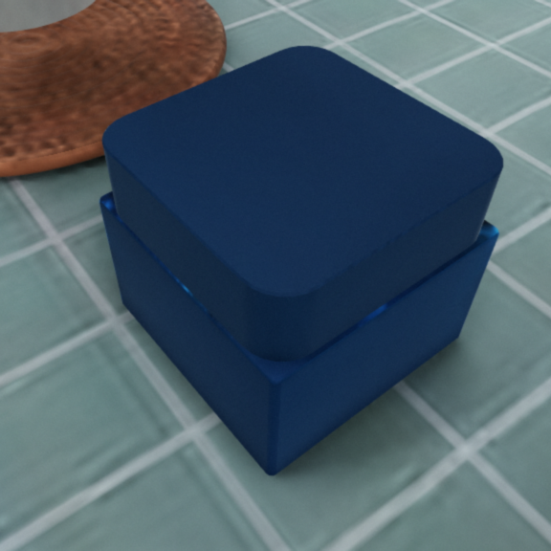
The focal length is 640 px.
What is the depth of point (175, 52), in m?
0.249
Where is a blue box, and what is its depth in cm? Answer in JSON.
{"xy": [319, 245], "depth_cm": 10.9}
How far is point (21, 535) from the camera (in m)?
0.133
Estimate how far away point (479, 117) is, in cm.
22.8
